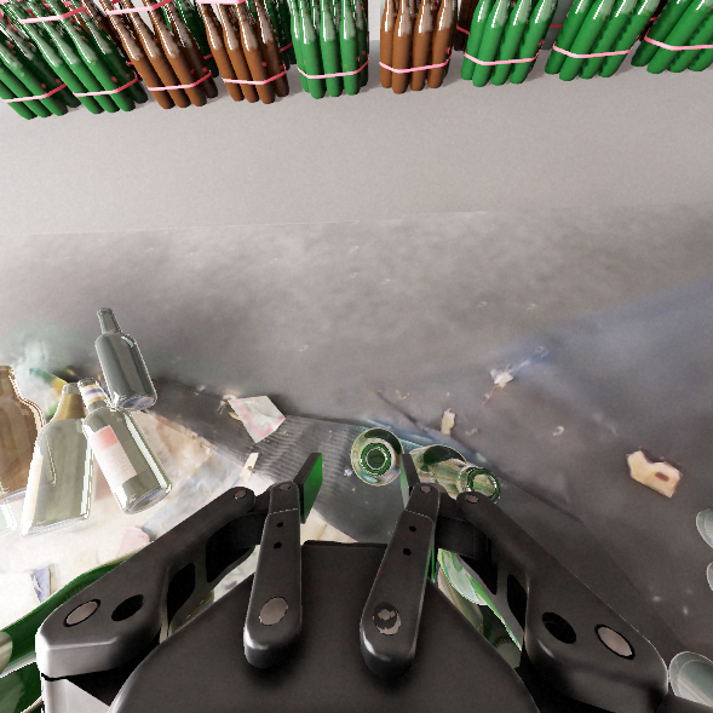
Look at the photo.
Of the green glass bottle located at 383,446 and the surface at 274,78, which lies nearer to the camera? The green glass bottle located at 383,446
Of the surface at 47,637 and the surface at 32,73, which lies nearer to the camera? The surface at 47,637
Of the surface at 471,44 and the surface at 30,481, which lies nearer to the camera? The surface at 30,481
